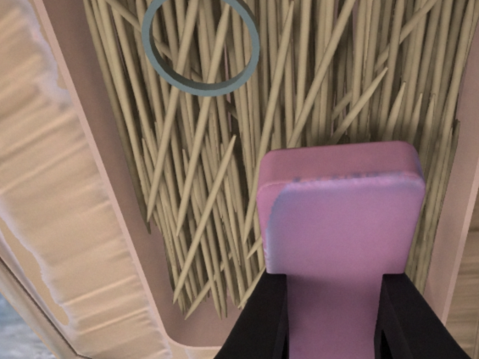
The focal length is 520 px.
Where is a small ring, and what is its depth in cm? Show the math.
Position in the image: (234, 2)
Edges: (146, 10), (256, 65)
Span in the image = √((256 − 146)² + (65 − 10)²) = 123 px
Real span ≈ 2.0 cm
Distance = focal length × real span / span in the image = 520 × 2.0 / 123 = 8.5 cm
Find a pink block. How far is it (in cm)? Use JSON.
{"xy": [351, 219], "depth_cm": 8.8}
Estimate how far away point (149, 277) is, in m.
0.133
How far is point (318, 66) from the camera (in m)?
0.100
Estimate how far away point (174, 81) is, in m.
0.097
